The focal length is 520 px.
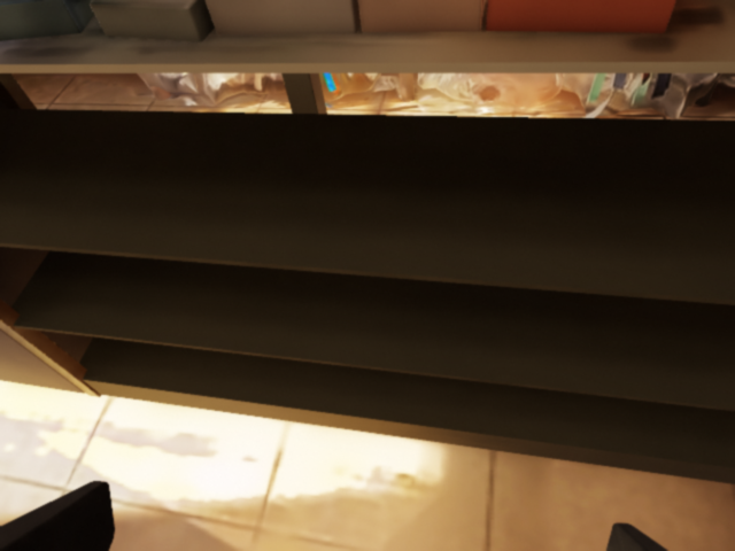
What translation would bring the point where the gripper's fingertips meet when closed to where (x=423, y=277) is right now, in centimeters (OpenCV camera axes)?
(5.5, -4.9, 39.5)

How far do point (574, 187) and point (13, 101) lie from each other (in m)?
0.788

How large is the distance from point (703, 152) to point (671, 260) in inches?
6.25

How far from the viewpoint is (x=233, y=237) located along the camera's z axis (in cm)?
55.8

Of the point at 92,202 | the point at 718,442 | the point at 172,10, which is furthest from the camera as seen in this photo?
the point at 718,442

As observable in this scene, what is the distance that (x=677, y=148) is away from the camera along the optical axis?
559 mm

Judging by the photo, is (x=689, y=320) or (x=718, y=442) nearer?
(x=689, y=320)

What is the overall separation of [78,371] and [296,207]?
2.033ft

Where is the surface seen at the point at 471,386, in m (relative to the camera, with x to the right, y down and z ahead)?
(0.169, 0.180, 0.850)

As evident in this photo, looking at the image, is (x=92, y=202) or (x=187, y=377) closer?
(x=92, y=202)

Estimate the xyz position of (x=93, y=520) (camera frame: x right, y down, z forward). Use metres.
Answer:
(-0.052, 0.046, 0.099)

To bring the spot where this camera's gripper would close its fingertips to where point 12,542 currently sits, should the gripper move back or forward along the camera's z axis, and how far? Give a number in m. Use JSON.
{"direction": "back", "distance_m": 0.028}

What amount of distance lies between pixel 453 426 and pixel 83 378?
0.664 m

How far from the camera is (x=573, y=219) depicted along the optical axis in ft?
1.699

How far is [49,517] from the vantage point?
0.086 metres

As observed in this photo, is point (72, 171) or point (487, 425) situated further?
point (487, 425)

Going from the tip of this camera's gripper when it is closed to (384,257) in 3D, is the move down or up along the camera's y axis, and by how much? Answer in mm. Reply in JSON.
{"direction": "up", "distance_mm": 68}

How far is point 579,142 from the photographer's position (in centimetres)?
58.2

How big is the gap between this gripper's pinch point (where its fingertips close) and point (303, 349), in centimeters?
61.1

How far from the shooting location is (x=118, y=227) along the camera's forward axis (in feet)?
1.928

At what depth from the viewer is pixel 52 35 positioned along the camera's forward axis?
1.306ft

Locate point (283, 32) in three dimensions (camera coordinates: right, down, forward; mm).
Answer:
(-58, -167, 358)

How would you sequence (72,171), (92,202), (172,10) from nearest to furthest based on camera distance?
1. (172,10)
2. (92,202)
3. (72,171)

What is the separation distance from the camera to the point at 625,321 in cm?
67.6

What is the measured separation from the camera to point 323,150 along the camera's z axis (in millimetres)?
626

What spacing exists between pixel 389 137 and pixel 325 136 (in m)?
0.080

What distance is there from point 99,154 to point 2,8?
304 mm
